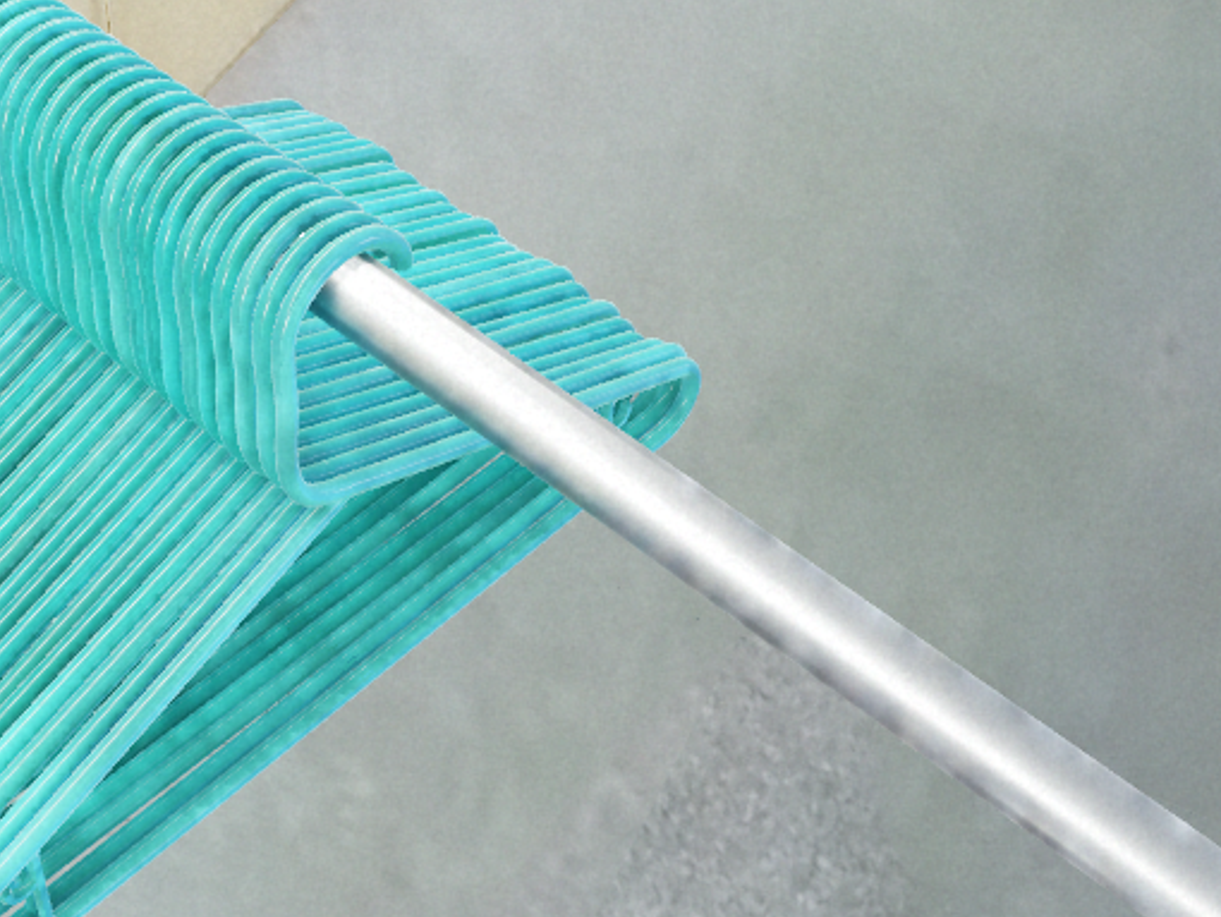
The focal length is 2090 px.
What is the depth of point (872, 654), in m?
0.56
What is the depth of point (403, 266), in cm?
67.6
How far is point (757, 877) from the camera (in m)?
2.37
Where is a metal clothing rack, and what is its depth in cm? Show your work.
Pixel: (551, 432)
Opposite edges: (881, 726), (935, 650)
Span in the image = sqrt((935 - 881)^2 + (726 - 650)^2) = 93 px
Actual span ≈ 2.5 cm
Distance = focal length * actual span / span in the image = 2090 * 2.5 / 93 = 56.2 cm
